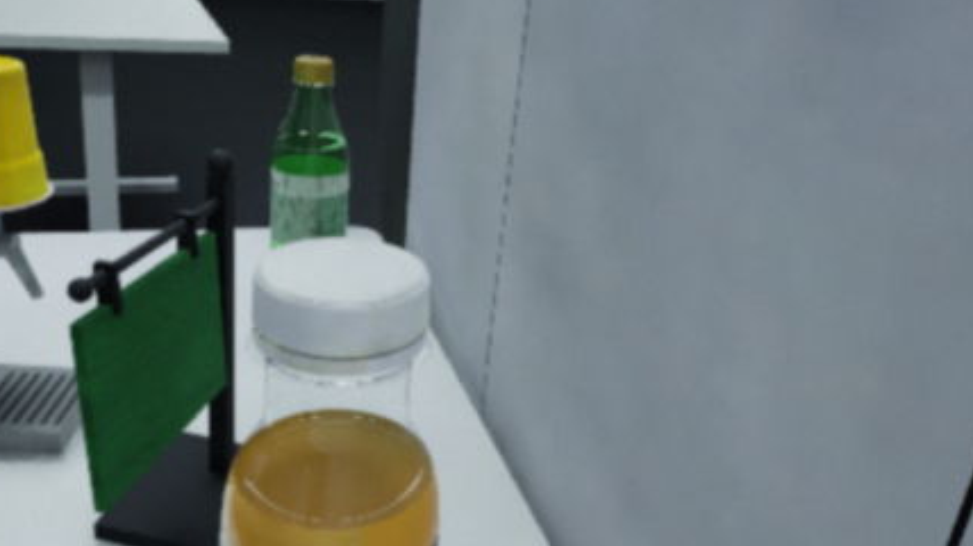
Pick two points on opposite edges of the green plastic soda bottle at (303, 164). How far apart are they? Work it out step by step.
Real span ≈ 6.1 cm
Edge pixels: (271, 164), (349, 164)
Span in the image = 349 - 271 = 78 px
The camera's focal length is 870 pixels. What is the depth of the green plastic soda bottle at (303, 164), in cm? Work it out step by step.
Depth = focal length · real span / span in the image = 870 · 6.1 / 78 = 68.0 cm
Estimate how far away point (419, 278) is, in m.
0.19
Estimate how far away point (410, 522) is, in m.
0.20
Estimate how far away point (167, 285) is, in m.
0.45
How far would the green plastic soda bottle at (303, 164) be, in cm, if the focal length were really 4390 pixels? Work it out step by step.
Depth = focal length · real span / span in the image = 4390 · 6.1 / 78 = 343.3 cm
